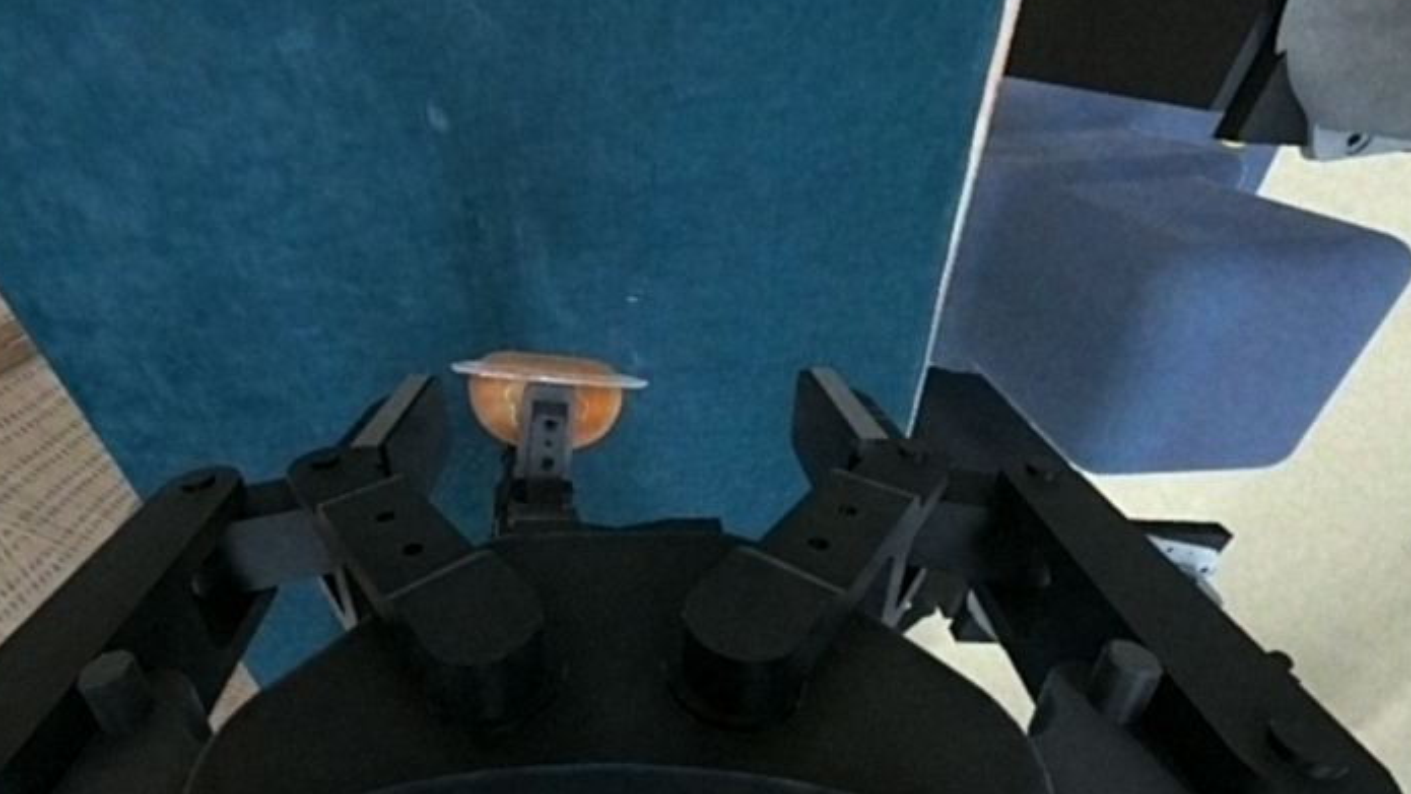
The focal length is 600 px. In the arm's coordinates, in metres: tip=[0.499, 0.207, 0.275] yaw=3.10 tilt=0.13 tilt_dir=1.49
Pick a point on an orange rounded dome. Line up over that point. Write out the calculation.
Orange rounded dome: at (498, 409)
Where the gripper would land: (623, 160)
Offset right in the picture ~ -0.055 m
Offset up in the picture ~ -0.060 m
Picture right, in the arm's axes = (cos(yaw), sin(yaw)) = (cos(3.10), sin(3.10)) = (-0.999, 0.042)
Picture up, in the arm's axes = (-sin(yaw), cos(yaw)) = (-0.042, -0.999)
Move = offset right * picture right + offset up * picture up = -0.055 * (-0.999, 0.042) + (-0.060) * (-0.042, -0.999) = (0.057, 0.058) m
New position = tip + move = (0.499, 0.207) + (0.057, 0.058) = (0.556, 0.265) m
Length of the move = sqrt(0.057**2 + 0.058**2) = 0.081 m
Lined up to begin with (within 0.02 m)? 0.081 >= 0.02, so no
